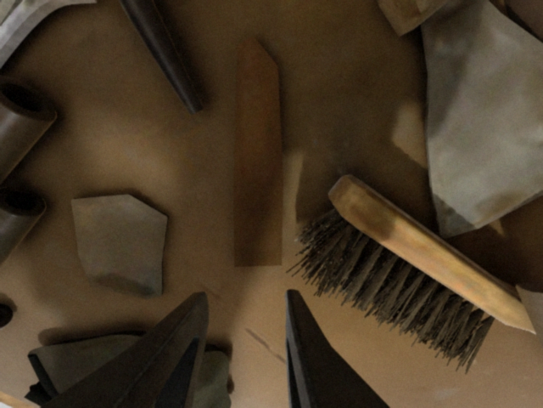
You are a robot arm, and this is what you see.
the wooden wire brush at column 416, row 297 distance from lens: 106 mm
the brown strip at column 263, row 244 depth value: 119 mm
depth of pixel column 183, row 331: 70 mm
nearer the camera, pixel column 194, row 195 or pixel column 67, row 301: pixel column 194, row 195
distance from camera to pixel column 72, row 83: 92 mm
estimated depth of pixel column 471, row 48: 80 mm
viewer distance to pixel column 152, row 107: 96 mm
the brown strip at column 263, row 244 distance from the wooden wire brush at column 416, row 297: 73 mm
